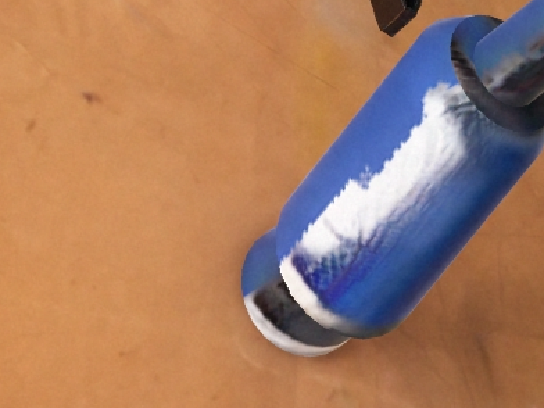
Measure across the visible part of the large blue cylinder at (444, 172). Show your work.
Real size ≈ 6.8 cm
Opposite edges: (362, 106), (492, 211)
Apparent size = √((492 - 362)² + (211 - 106)²) = 167 px
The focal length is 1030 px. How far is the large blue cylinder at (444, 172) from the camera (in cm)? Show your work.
Depth = focal length · real size / apparent size = 1030 · 6.8 / 167 = 41.9 cm
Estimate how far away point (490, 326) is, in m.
0.583
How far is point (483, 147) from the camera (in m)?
0.384
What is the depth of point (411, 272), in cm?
43.5
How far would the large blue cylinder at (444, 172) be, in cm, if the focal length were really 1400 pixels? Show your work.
Depth = focal length · real size / apparent size = 1400 · 6.8 / 167 = 57.0 cm
